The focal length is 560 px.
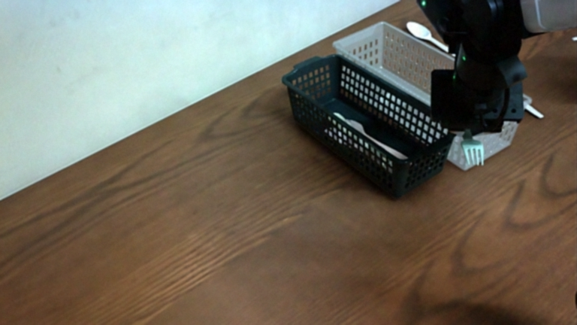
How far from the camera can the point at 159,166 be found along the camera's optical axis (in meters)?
0.915

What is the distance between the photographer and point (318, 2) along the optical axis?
1144mm

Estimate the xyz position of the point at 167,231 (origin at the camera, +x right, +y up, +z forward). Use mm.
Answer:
(-174, -99, 805)

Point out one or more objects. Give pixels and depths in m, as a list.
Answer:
- clear plastic basket [346, 42]: 1.018 m
- mint green fork [466, 144]: 0.698 m
- dark plastic basket [402, 176]: 0.783 m
- white spoon [411, 26]: 1.198 m

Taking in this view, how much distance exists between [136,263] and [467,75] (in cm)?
48.8

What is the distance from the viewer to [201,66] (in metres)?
1.020

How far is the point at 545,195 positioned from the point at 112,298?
61.9 centimetres

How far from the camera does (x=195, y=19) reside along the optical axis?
964 millimetres

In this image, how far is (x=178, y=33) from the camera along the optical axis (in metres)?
0.953

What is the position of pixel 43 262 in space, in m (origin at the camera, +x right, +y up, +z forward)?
(-0.337, -0.138, 0.773)

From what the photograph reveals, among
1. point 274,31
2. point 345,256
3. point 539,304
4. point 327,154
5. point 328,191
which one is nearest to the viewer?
point 539,304

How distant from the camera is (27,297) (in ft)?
2.395

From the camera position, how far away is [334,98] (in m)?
1.020

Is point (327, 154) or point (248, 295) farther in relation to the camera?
point (327, 154)

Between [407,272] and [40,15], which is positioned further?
[40,15]

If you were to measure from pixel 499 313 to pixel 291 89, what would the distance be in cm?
48.3

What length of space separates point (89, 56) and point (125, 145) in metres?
0.168

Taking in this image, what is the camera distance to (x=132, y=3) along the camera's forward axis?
87.1cm
